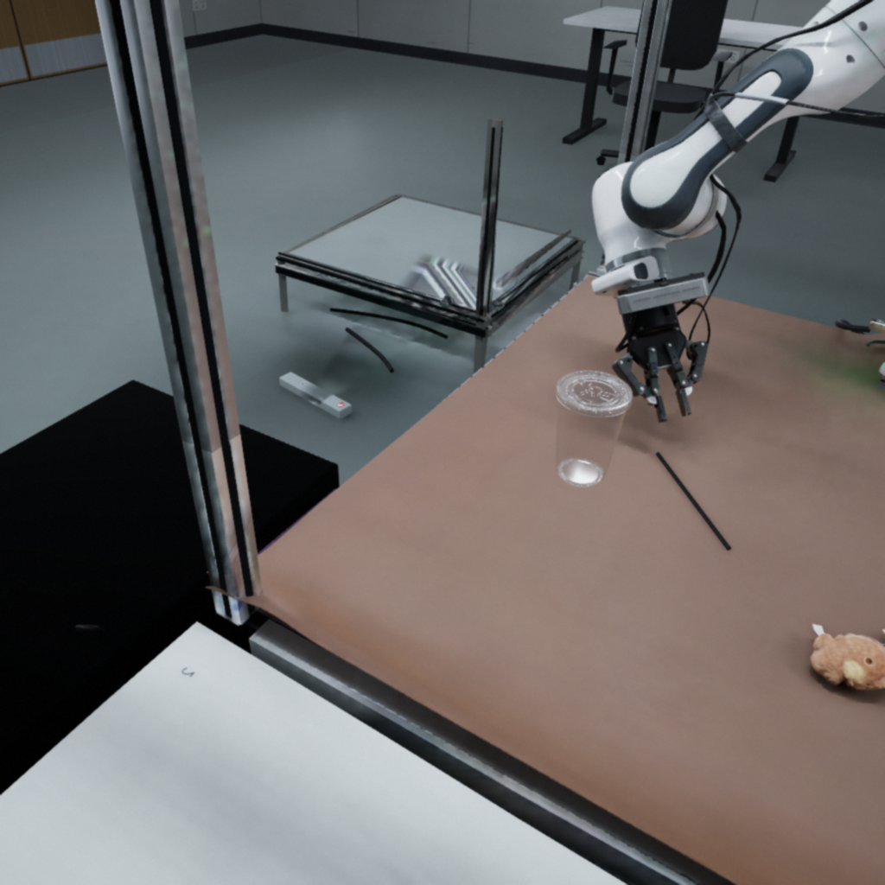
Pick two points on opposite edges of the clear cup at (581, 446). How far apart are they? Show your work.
Physical size ≈ 7.8 cm
Edges: (556, 442), (613, 451)
Size in the image = √((613 - 556)² + (451 - 442)²) = 58 px
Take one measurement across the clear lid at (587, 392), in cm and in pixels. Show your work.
Physical size ≈ 9.9 cm
Edges: (556, 387), (631, 400)
Size in the image = √((631 - 556)² + (400 - 387)²) = 76 px
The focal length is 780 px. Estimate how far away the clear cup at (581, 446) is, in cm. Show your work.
Distance = focal length × physical size / size in the image = 780 × 7.8 / 58 = 104.9 cm
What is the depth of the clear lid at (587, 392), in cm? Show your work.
Distance = focal length × physical size / size in the image = 780 × 9.9 / 76 = 101.6 cm
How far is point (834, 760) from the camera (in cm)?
77.6
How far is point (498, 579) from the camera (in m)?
0.96
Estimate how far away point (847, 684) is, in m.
0.83
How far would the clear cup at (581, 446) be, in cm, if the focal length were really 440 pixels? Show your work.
Distance = focal length × physical size / size in the image = 440 × 7.8 / 58 = 59.2 cm
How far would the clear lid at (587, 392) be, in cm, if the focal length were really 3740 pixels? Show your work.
Distance = focal length × physical size / size in the image = 3740 × 9.9 / 76 = 487.2 cm
